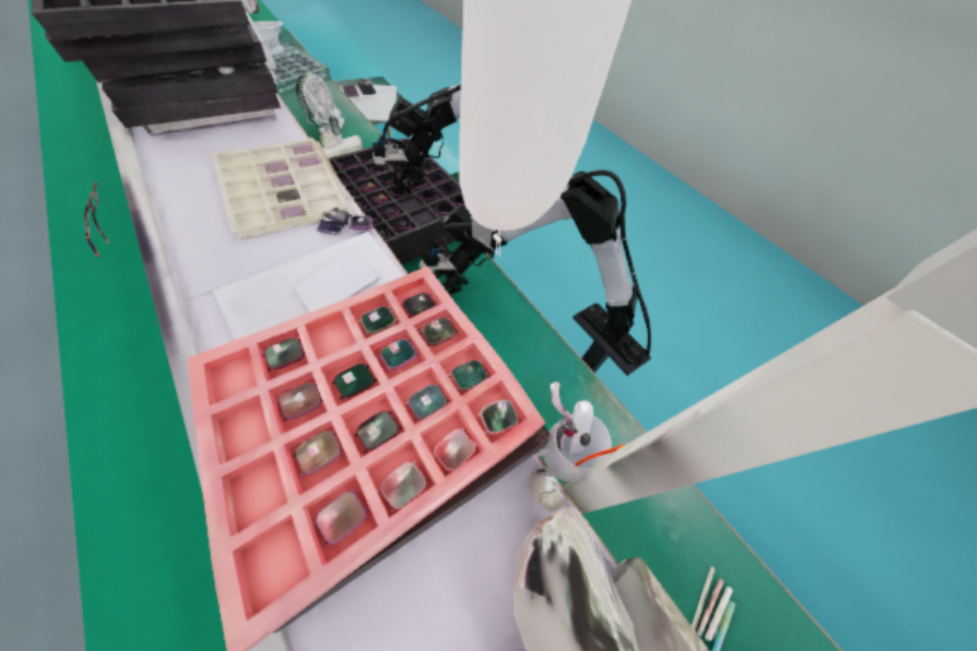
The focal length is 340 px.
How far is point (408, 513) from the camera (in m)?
0.356
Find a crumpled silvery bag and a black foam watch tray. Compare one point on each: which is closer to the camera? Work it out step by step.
Crumpled silvery bag: at (564, 645), depth ≈ 31.6 cm
Black foam watch tray: at (421, 215), depth ≈ 101.9 cm
Compare the depths: 31.6 < 101.9
Closer to the camera: crumpled silvery bag
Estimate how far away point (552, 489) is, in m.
0.440
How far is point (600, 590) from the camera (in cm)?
35.8
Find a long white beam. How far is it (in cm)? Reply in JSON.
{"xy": [806, 387], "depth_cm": 17.4}
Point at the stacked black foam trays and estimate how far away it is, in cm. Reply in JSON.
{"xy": [149, 0], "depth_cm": 71.1}
